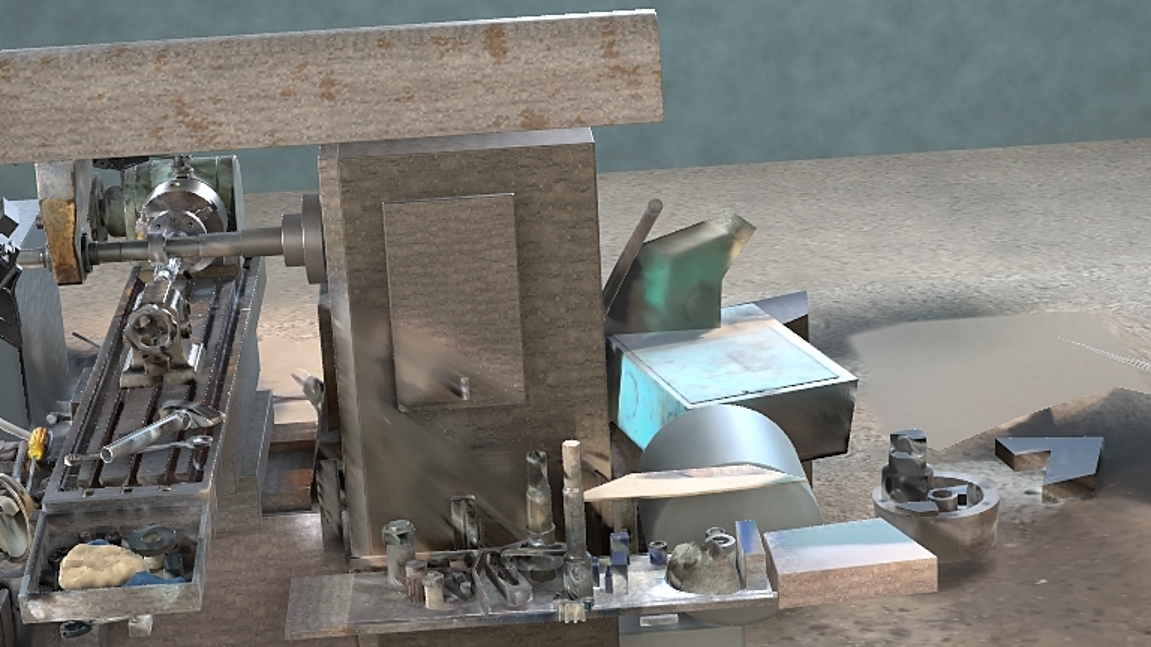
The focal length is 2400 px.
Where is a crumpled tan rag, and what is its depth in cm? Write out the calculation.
Location: (87, 575)
Edges: (59, 566), (146, 566)
Size in the image = 146 − 59 = 87 px
Real size ≈ 11.7 cm
Depth = focal length × real size / size in the image = 2400 × 11.7 / 87 = 322.8 cm
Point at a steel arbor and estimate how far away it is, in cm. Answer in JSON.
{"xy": [254, 241], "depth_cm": 394.3}
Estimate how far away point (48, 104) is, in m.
3.796
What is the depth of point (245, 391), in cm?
403.0
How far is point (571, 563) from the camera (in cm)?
372.2
